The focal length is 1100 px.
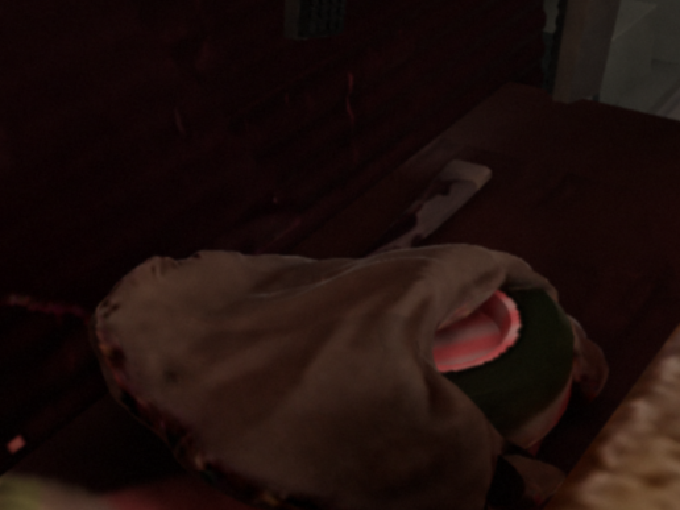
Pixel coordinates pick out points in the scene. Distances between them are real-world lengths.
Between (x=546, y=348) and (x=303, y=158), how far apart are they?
0.648 feet

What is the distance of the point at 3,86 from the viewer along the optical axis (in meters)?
0.365

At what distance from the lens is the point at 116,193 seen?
0.421 meters

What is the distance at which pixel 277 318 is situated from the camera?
0.356m

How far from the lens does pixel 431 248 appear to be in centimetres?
36.6

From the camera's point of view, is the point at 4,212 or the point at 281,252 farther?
the point at 281,252

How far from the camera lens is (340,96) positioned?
0.525m

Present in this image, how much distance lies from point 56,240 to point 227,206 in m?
0.091

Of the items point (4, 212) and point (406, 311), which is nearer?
point (406, 311)

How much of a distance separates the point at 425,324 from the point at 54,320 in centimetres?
15.8

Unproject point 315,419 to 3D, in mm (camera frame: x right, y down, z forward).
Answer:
(-7, 47, 323)

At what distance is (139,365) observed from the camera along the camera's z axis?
0.365m

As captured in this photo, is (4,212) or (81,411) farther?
(81,411)

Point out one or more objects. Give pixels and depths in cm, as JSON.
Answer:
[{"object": "thin flat strip", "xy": [444, 199], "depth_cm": 54.2}, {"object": "beige rag", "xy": [261, 398], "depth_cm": 33.6}]

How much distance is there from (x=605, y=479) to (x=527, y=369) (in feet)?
0.650

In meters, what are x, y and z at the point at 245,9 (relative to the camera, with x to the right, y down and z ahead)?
(-0.038, -0.100, 0.449)

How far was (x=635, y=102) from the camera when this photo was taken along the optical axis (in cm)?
189.1

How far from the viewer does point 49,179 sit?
0.393m
